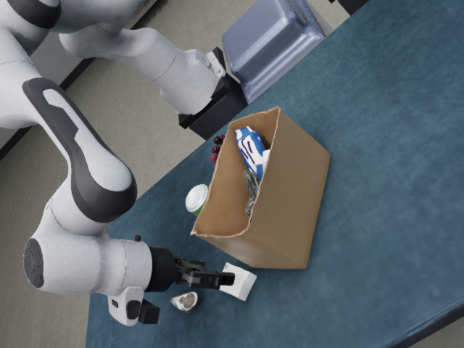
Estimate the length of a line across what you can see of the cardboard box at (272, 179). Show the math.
Physical size ≈ 26.1 cm
Edges: (244, 262), (293, 121)
Apparent size = √((293 − 244)² + (262 − 121)²) = 149 px
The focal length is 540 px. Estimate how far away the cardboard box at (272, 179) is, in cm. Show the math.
Distance from the camera = focal length × physical size / apparent size = 540 × 26.1 / 149 = 94.6 cm
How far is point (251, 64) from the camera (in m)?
1.385
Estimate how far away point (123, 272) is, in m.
0.807
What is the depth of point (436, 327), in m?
0.707
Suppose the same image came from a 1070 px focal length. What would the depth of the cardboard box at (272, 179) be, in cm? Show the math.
Distance from the camera = focal length × physical size / apparent size = 1070 × 26.1 / 149 = 187.4 cm
